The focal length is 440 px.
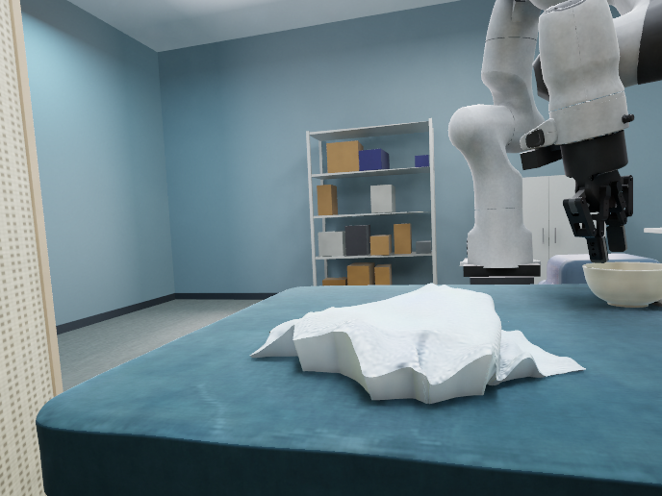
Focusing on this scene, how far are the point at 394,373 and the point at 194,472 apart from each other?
0.160 metres

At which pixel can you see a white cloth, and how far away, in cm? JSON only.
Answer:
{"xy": [457, 333], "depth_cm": 38.4}

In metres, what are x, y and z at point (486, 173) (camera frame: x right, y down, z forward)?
(0.368, -0.175, 1.036)

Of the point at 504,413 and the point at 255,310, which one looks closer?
the point at 504,413

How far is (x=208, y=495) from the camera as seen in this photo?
0.982 ft

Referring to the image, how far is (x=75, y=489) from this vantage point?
32.9 cm

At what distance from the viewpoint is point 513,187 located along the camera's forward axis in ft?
3.371

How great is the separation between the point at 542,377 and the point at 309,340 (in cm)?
20.8

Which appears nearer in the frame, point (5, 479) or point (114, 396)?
point (114, 396)

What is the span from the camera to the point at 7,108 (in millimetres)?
894

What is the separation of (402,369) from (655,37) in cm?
56.6

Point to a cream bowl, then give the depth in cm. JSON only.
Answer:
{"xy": [631, 282], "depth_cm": 60.8}

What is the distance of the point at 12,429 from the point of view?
838mm

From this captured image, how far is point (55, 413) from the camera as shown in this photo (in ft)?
1.138

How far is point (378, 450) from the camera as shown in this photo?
0.890 feet

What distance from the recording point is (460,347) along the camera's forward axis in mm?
365

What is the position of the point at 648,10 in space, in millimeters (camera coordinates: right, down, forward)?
(418, -313, 584)

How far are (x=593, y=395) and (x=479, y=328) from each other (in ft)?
0.325

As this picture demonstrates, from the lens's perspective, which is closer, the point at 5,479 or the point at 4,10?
the point at 5,479
